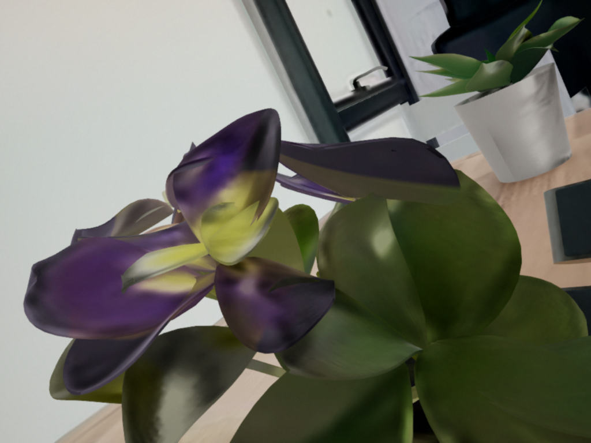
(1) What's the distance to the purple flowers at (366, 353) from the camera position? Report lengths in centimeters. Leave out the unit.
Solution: 7.0
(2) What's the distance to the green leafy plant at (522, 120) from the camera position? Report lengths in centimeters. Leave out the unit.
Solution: 49.4
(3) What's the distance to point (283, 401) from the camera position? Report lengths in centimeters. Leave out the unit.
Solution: 7.9
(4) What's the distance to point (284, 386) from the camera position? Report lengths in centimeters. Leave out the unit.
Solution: 8.0
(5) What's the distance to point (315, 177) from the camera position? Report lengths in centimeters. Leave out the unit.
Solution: 10.9
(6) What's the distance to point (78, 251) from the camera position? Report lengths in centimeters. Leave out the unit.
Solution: 9.4
